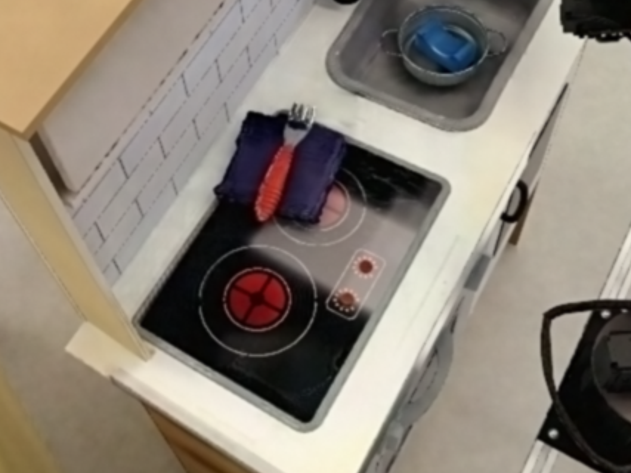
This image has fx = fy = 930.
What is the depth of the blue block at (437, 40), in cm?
101.9
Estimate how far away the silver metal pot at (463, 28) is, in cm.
106.7
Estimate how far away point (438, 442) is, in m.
1.422
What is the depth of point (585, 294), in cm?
151.9
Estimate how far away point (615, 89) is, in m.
1.721
